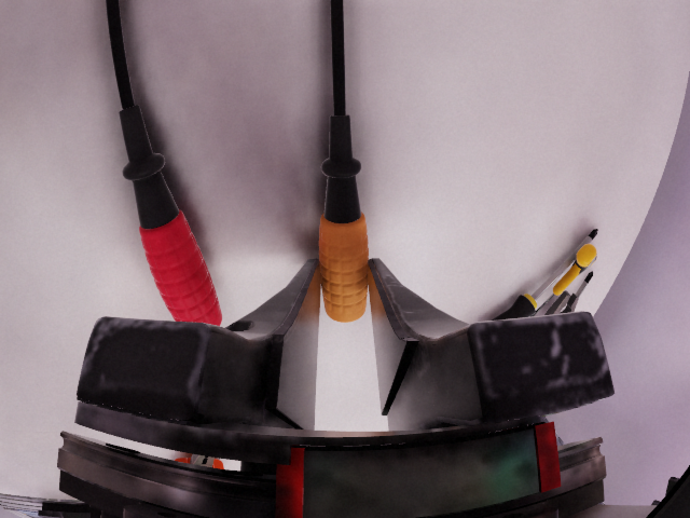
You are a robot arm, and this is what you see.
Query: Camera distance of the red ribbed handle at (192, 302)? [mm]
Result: approximately 119 mm
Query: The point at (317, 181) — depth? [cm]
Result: approximately 13.4 cm
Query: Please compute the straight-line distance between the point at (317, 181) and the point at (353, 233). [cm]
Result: approximately 2.7 cm
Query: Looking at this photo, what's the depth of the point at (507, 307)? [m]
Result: approximately 0.261 m
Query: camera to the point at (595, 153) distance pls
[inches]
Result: approximately 7.4 in
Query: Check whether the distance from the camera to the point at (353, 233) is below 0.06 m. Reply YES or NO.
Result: NO
